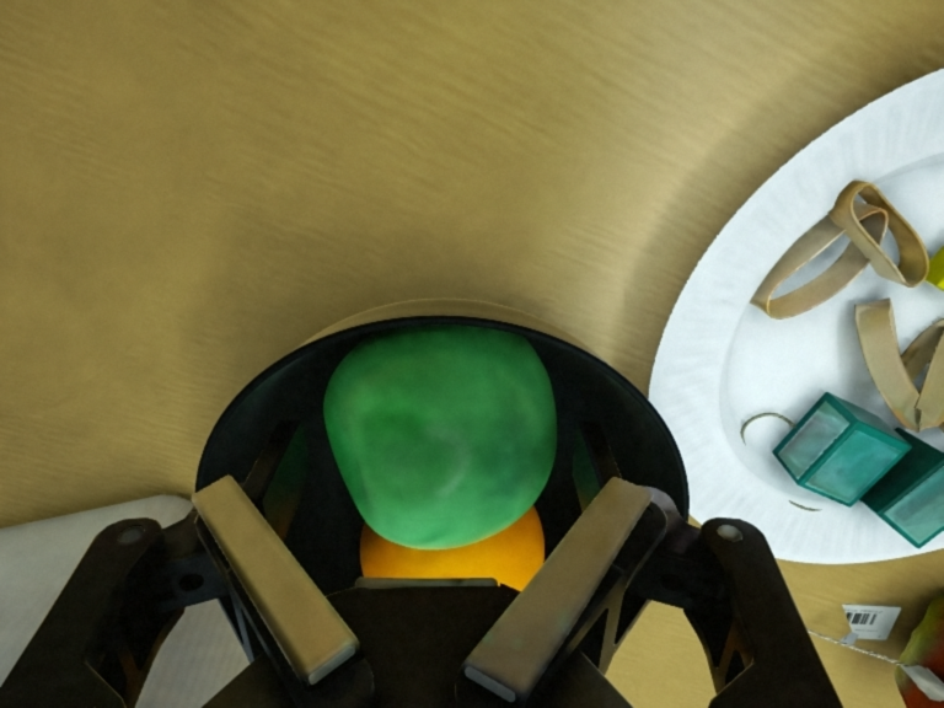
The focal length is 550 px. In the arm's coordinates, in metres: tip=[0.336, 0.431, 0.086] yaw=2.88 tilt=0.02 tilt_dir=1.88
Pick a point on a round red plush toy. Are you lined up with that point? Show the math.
Round red plush toy: pixel (927, 645)
Going straight down, the gripper lands at: (447, 367)
Error right in the image ≈ 0.248 m
Error up in the image ≈ -0.159 m
Image right, in the arm's axes = (cos(yaw), sin(yaw)) = (cos(2.88), sin(2.88)) = (-0.966, 0.259)
Image up, in the arm's axes = (-sin(yaw), cos(yaw)) = (-0.259, -0.966)
Move = error right × image right + error up × image up = 0.248 × (-0.966, 0.259) + (-0.159) × (-0.259, -0.966) = (-0.198, 0.218) m
New position = tip + move = (0.336, 0.431) + (-0.198, 0.218) = (0.138, 0.649) m
Distance to move = √((-0.198)² + 0.218²) = 0.294 m
Lined up (within 0.02 m)? 0.294 ≥ 0.02, so no
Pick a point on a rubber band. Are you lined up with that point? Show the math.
Rubber band: pixel (865, 223)
Going straight down, the gripper lands at: (447, 367)
Error right in the image ≈ 0.156 m
Error up in the image ≈ 0.057 m
Image right, in the arm's axes = (cos(yaw), sin(yaw)) = (cos(2.88), sin(2.88)) = (-0.966, 0.259)
Image up, in the arm's axes = (-sin(yaw), cos(yaw)) = (-0.259, -0.966)
Move = error right × image right + error up × image up = 0.156 × (-0.966, 0.259) + 0.057 × (-0.259, -0.966) = (-0.165, -0.015) m
New position = tip + move = (0.336, 0.431) + (-0.165, -0.015) = (0.171, 0.416) m
Distance to move = √((-0.165)² + (-0.015)²) = 0.166 m
Lined up (within 0.02 m)? 0.166 ≥ 0.02, so no
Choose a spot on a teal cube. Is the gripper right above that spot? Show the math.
Teal cube: pixel (853, 436)
Going straight down, the gripper lands at: (447, 367)
Error right in the image ≈ 0.168 m
Error up in the image ≈ -0.028 m
Image right, in the arm's axes = (cos(yaw), sin(yaw)) = (cos(2.88), sin(2.88)) = (-0.966, 0.259)
Image up, in the arm's axes = (-sin(yaw), cos(yaw)) = (-0.259, -0.966)
Move = error right × image right + error up × image up = 0.168 × (-0.966, 0.259) + (-0.028) × (-0.259, -0.966) = (-0.155, 0.071) m
New position = tip + move = (0.336, 0.431) + (-0.155, 0.071) = (0.181, 0.502) m
Distance to move = √((-0.155)² + 0.071²) = 0.170 m
Lined up (within 0.02 m)? 0.170 ≥ 0.02, so no
